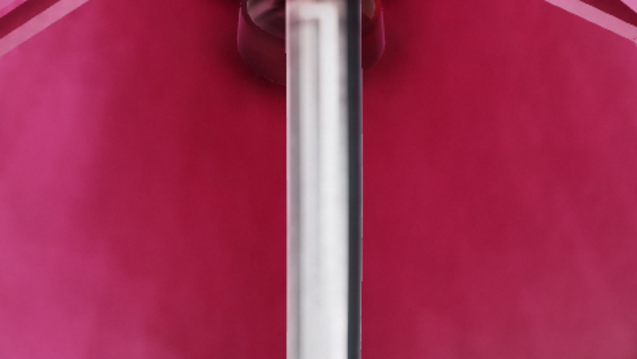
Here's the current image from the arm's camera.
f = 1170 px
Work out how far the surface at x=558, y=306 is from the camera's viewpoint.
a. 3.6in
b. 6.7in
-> b.
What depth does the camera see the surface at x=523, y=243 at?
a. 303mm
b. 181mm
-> b.
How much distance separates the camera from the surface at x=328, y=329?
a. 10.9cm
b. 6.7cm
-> a.
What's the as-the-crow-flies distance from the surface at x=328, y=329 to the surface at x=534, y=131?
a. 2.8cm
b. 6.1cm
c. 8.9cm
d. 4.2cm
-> c.
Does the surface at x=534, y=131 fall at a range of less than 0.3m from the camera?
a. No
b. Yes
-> b.
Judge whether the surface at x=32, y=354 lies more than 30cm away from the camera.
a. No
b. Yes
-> a.
